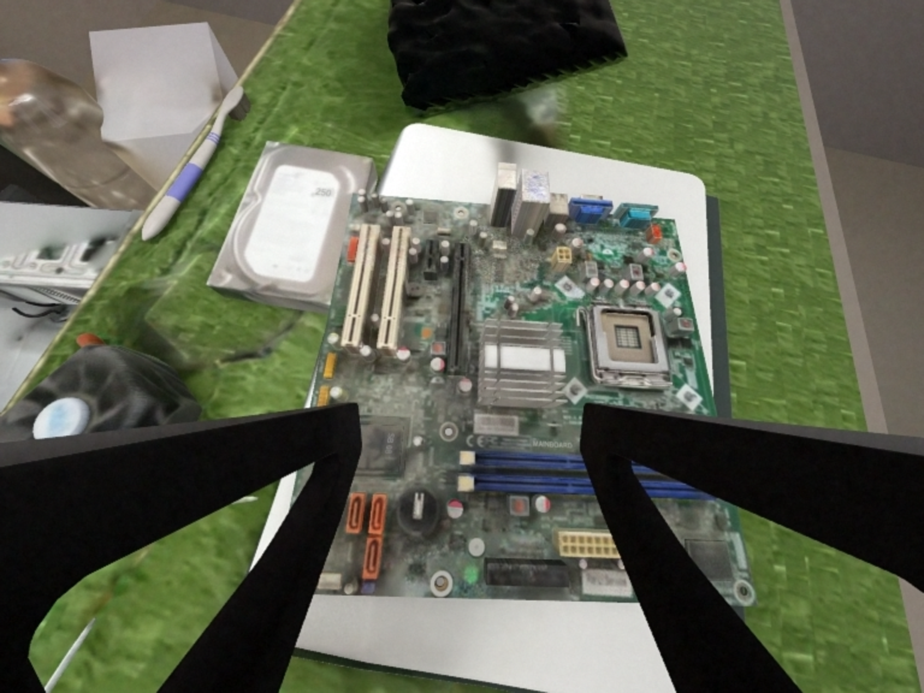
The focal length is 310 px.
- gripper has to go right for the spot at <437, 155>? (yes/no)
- No
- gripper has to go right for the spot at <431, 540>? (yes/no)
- No
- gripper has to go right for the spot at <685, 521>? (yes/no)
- Yes
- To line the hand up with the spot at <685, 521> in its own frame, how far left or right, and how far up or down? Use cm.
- Right: 12.0 cm and down: 9.4 cm
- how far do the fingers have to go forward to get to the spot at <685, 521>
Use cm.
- 6.3 cm
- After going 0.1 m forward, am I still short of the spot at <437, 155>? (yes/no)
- Yes
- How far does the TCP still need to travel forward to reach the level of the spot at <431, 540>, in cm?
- 5.2 cm
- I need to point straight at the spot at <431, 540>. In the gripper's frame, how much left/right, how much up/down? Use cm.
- Left: 1.8 cm and down: 9.5 cm
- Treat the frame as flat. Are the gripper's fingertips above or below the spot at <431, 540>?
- Above
